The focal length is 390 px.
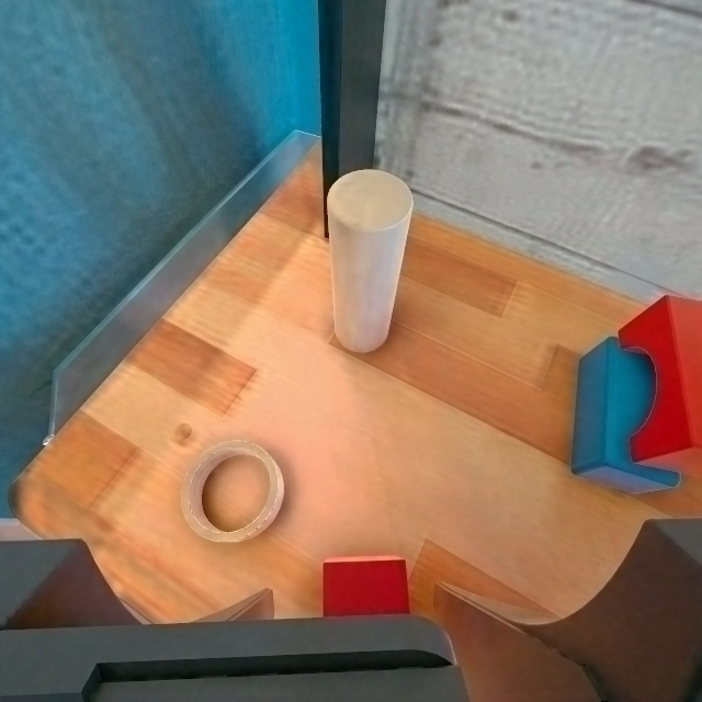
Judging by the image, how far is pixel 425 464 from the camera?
178 mm

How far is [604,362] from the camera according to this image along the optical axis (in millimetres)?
173

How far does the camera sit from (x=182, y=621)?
0.495ft

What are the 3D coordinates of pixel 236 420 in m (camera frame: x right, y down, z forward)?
(-0.055, 0.034, 0.186)

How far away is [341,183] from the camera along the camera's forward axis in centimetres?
13.1

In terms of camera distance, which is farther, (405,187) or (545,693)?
(405,187)

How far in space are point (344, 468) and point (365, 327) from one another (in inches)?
2.58

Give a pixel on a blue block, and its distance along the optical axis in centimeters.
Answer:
[600,444], 15.7 centimeters

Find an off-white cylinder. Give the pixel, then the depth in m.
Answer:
[370,276], 0.143 m

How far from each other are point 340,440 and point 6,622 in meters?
0.151

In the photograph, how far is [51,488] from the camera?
0.564ft

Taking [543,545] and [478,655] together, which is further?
[543,545]

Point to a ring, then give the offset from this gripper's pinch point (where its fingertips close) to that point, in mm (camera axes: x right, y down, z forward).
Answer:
(193, 501), offset (-66, -26, 21)

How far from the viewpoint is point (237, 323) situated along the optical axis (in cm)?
21.0

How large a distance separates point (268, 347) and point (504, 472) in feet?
0.428

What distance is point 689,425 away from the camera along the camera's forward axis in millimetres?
127

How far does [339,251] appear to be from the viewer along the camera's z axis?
0.137m

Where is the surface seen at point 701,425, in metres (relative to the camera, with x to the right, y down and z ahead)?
(0.115, 0.024, 0.126)

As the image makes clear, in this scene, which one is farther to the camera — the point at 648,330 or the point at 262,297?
the point at 262,297

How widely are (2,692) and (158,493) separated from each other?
0.523ft
